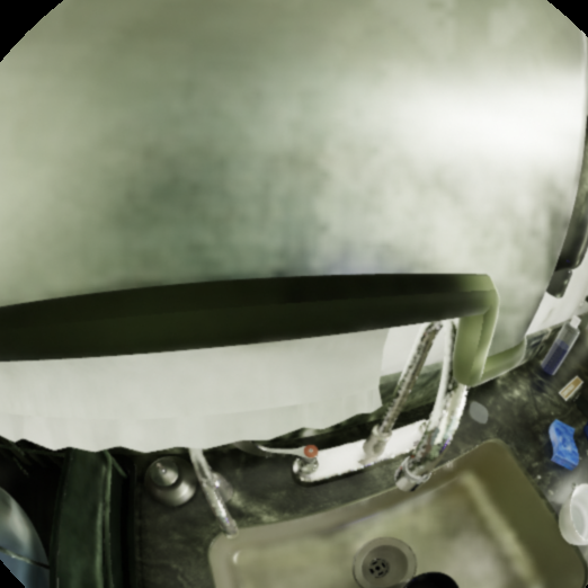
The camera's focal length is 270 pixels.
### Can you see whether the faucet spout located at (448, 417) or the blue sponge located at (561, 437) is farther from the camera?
the blue sponge

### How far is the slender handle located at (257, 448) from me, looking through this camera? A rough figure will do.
29cm

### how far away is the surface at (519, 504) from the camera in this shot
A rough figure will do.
27cm

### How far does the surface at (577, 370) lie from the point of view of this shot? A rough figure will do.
50cm

